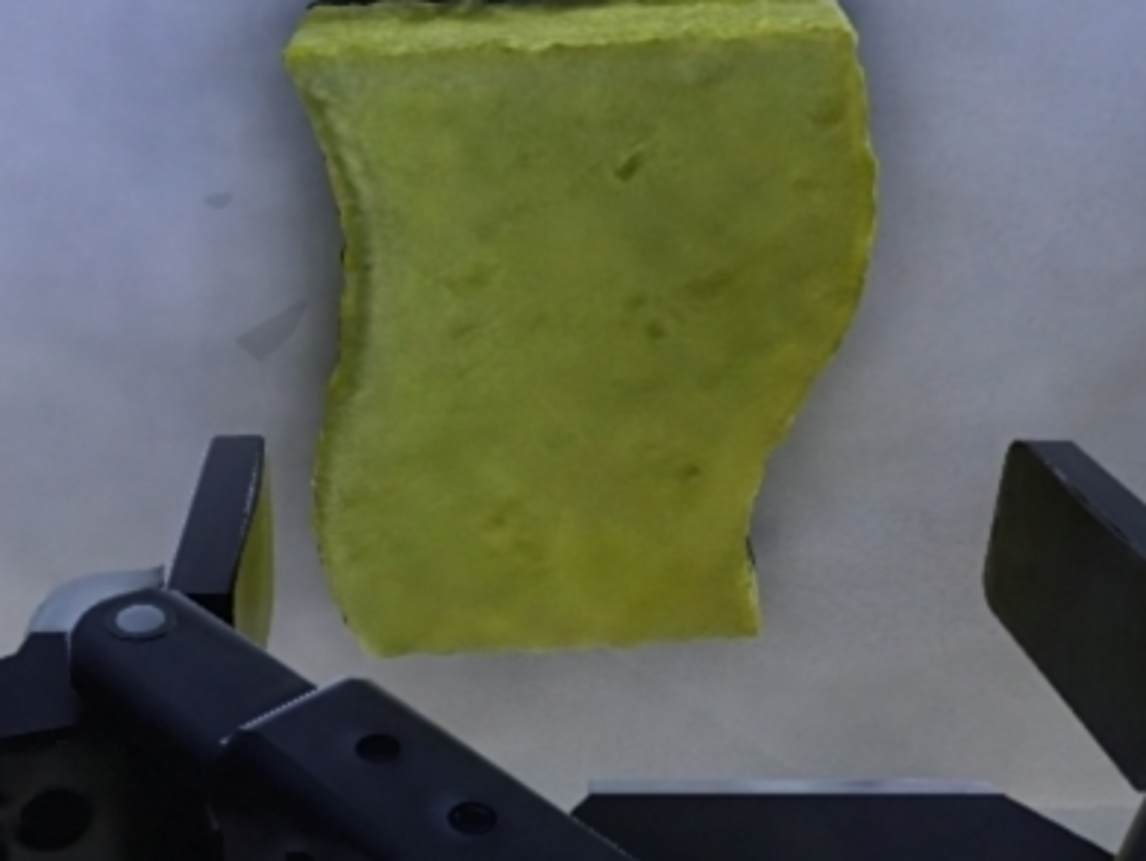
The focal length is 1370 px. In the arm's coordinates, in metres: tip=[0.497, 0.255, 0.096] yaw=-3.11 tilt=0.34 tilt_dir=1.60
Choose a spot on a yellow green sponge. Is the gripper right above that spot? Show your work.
Yellow green sponge: at (703, 151)
Spot straight below the gripper: (588, 327)
Offset right in the picture ≈ 0.011 m
Offset up in the picture ≈ 0.030 m
Picture right, in the arm's axes = (cos(yaw), sin(yaw)) = (cos(-3.11), sin(-3.11)) = (-1.000, -0.032)
Picture up, in the arm's axes = (-sin(yaw), cos(yaw)) = (0.032, -1.000)
Move = offset right × picture right + offset up × picture up = 0.011 × (-1.000, -0.032) + 0.030 × (0.032, -1.000) = (-0.010, -0.030) m
Target = tip + move = (0.497, 0.255) + (-0.010, -0.030) = (0.487, 0.225) m
Length of the move = √((-0.010)² + (-0.030)²) = 0.032 m
Lined up (within 0.02 m)? 0.032 ≥ 0.02, so no
